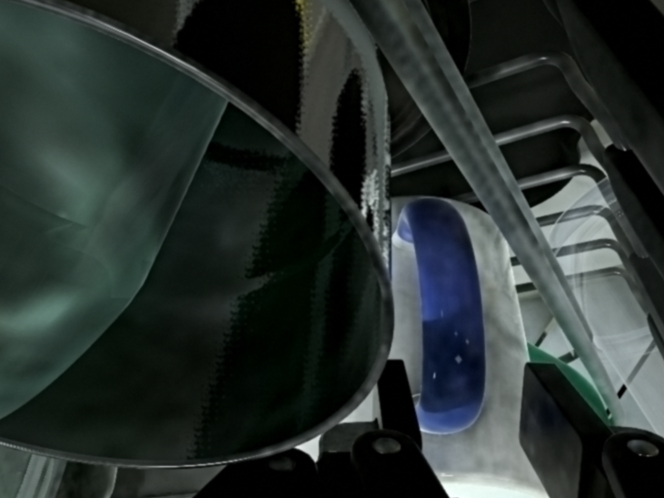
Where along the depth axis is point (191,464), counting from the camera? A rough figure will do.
~0.09 m.
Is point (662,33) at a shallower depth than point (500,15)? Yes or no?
Yes.
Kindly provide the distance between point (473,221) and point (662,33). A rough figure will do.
~0.14 m.
